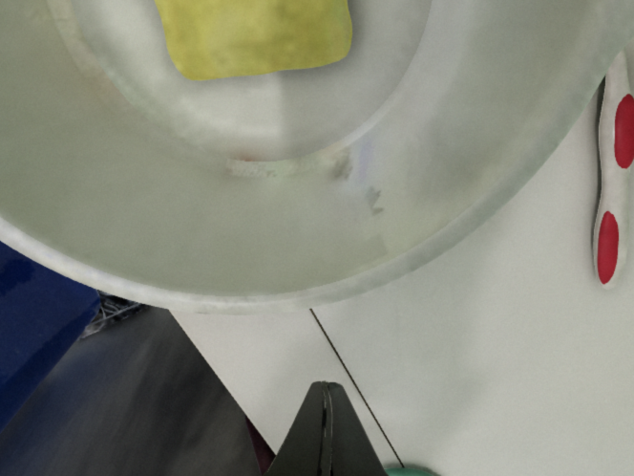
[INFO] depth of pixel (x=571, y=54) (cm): 10.7
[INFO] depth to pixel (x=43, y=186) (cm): 13.9
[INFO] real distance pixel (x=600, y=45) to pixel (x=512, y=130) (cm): 2.7
